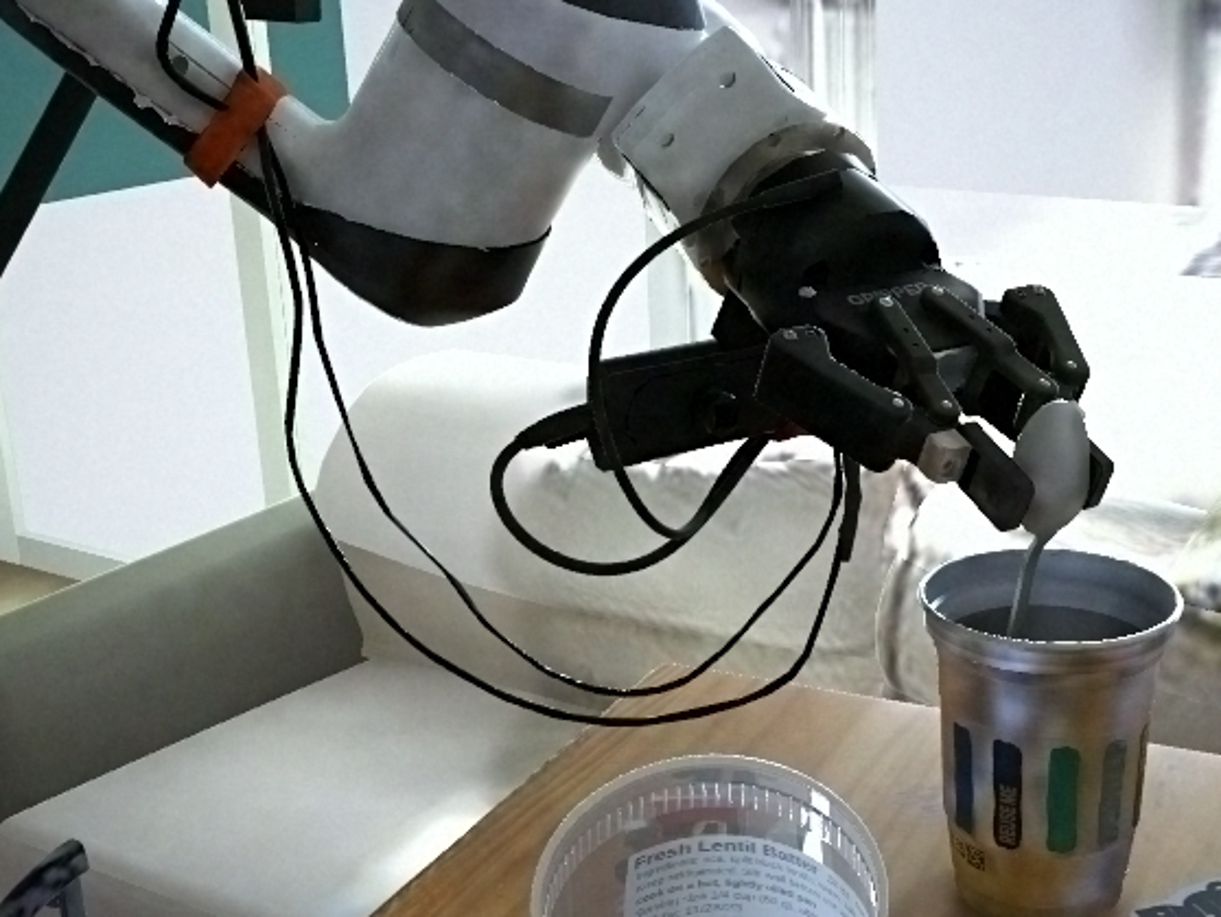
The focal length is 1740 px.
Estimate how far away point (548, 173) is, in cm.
70.3
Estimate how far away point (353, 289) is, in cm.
72.0
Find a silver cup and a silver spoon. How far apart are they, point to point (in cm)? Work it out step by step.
Silver cup: at (1025, 852), depth ≈ 64.0 cm
Silver spoon: at (1060, 491), depth ≈ 60.9 cm
Gap across the image ≈ 13.3 cm
Depth gap = 64.0 - 60.9 = 3.1 cm
Total distance = √(gap across the image² + depth gap²) = √(13.3² + 3.1²) = 13.7 cm
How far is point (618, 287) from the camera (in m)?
0.658
